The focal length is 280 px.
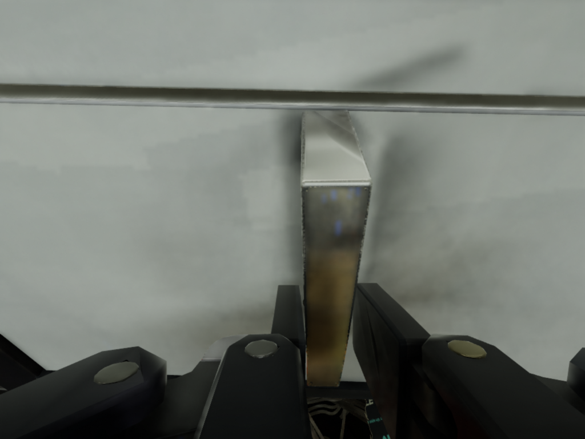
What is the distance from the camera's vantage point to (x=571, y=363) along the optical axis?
0.131ft

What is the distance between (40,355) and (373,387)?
192 millimetres

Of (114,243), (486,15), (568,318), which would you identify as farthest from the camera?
(568,318)

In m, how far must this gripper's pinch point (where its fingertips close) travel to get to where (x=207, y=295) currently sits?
0.056

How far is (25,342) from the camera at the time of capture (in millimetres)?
151

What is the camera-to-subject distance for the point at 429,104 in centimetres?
7.0

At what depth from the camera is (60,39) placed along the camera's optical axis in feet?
0.197

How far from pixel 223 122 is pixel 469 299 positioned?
0.116 m

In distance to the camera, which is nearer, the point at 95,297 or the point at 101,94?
the point at 101,94

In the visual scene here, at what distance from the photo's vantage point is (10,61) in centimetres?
6.3

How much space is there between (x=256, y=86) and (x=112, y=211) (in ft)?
0.209

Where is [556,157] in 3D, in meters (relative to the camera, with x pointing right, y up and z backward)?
(0.071, 0.017, -0.075)

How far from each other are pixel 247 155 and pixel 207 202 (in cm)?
2.1

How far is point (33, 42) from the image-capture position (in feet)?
0.199

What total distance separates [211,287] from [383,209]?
0.245 ft

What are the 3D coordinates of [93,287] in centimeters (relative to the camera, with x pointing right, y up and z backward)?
(-8.4, -2.9, -11.7)

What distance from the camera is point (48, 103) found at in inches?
2.75

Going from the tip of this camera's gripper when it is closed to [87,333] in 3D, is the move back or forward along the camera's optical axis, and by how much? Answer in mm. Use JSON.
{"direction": "forward", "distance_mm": 54}

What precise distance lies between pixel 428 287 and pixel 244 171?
3.35 inches

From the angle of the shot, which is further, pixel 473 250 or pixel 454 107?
pixel 473 250

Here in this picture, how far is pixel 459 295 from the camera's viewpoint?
0.114m

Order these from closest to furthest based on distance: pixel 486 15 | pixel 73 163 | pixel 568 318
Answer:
pixel 486 15 < pixel 73 163 < pixel 568 318

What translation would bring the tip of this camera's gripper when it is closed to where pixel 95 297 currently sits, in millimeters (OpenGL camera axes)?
(-97, -4, -34)

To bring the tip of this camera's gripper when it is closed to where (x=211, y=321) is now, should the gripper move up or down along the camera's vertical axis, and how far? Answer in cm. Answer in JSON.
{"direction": "down", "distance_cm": 1.8}

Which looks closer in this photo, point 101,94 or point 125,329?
point 101,94

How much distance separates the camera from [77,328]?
0.140 m

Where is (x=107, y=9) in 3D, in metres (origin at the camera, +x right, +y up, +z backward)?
(-0.038, 0.043, -0.057)
